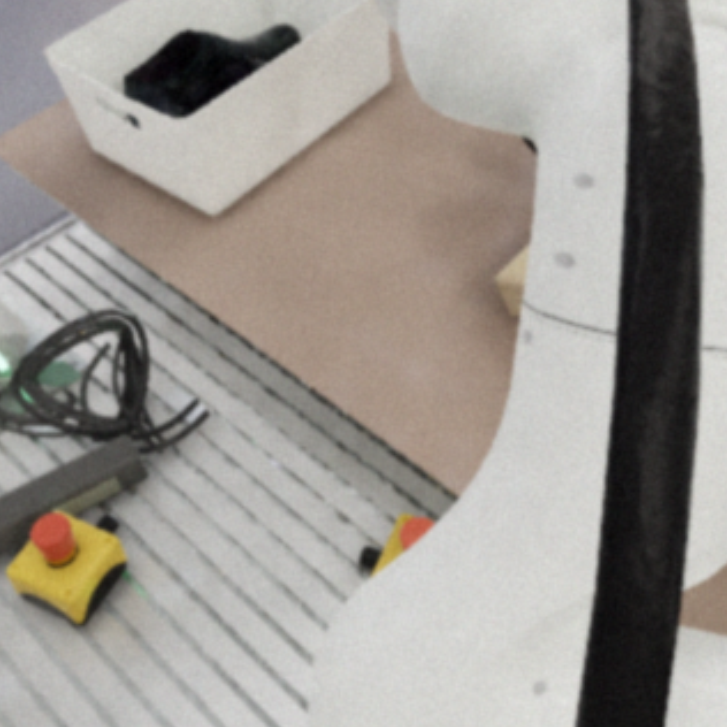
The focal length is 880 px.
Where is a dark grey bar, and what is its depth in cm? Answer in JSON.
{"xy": [86, 488], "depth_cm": 87.1}
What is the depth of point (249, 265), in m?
0.947
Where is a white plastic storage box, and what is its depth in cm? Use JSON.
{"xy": [205, 157], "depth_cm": 93.8}
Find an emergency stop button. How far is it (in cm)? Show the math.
Location: (79, 562)
Endpoints: (41, 609), (92, 527)
Span in the image = √((92 − 41)² + (609 − 527)²) = 97 px
Physical span ≈ 8.7 cm
Depth = focal length × physical span ÷ span in the image = 880 × 8.7 ÷ 97 = 78.9 cm
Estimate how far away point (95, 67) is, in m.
1.044
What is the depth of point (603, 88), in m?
0.322
